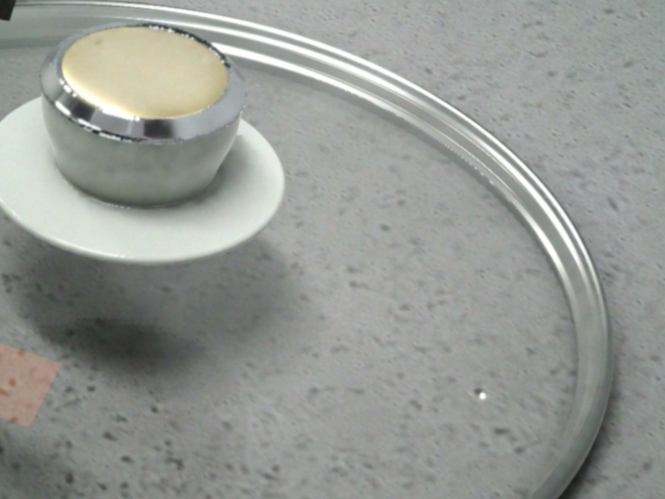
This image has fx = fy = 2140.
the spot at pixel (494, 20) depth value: 64.0 cm
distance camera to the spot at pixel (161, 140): 45.8 cm
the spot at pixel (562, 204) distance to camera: 56.8 cm
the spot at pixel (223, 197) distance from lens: 48.2 cm
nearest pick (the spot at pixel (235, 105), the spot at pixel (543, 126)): The spot at pixel (235, 105)
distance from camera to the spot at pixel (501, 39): 63.2 cm
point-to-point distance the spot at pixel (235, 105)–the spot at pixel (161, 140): 2.1 cm
